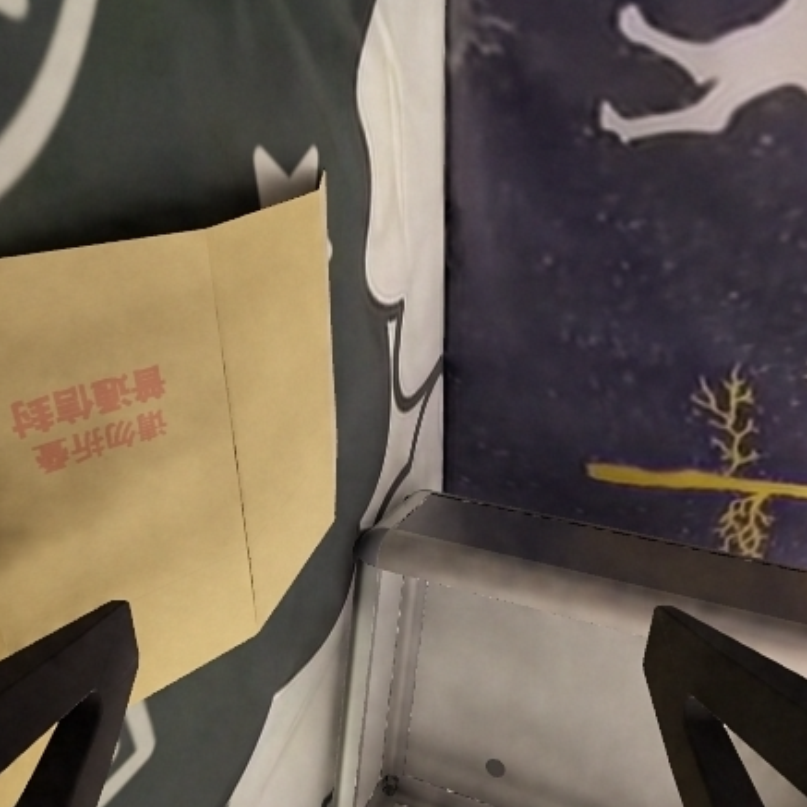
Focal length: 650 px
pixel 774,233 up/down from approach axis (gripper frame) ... Up: 3.6 centimeters.
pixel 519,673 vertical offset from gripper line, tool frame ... Down: 21.6 centimeters.
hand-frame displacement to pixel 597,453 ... Right: 12.7 centimeters, then down: 9.8 centimeters, then forward: 26.4 centimeters.
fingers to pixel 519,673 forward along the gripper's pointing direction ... 20.6 centimeters.
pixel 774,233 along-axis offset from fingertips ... 23.1 centimeters.
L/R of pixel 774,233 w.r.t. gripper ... Right.
